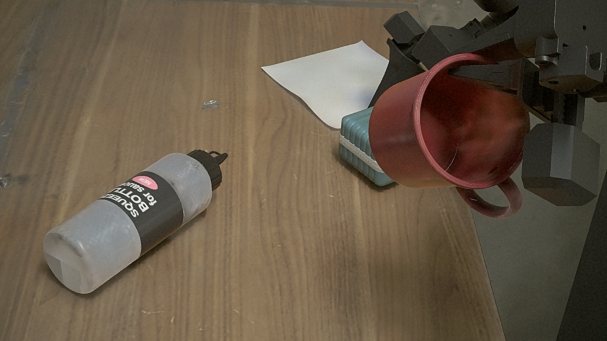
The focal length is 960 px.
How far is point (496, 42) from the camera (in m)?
0.63
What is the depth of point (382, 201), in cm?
94.8
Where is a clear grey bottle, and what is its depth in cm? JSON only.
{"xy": [104, 254], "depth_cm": 79.1}
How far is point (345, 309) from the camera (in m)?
0.82
